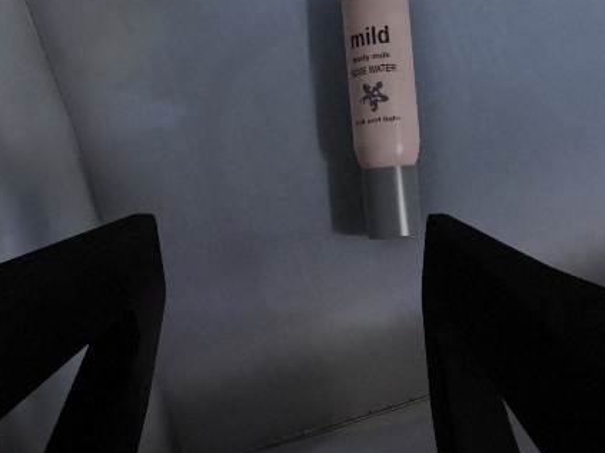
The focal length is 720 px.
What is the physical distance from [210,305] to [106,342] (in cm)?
13.7

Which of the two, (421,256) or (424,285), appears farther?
(421,256)

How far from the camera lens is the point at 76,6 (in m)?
0.226

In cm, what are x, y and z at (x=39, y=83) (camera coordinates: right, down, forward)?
(-7.7, -4.2, 21.3)

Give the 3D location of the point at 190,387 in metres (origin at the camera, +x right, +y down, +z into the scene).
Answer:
(-0.035, 0.051, 0.229)

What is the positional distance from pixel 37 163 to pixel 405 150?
0.100 m

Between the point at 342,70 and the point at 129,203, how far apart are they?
7.9cm

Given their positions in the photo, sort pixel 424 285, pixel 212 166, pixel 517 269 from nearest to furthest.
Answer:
pixel 517 269 → pixel 424 285 → pixel 212 166

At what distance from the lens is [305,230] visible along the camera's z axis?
22.5cm

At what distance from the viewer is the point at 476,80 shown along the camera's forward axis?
0.221m

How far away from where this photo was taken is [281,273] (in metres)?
0.226

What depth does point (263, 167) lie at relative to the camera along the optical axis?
22.5 cm

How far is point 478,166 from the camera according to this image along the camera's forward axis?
0.727ft

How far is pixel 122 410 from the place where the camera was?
8.6 cm

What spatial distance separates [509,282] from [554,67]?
0.178m

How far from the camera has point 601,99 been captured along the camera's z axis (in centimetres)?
21.9

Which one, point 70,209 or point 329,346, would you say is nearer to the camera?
point 70,209
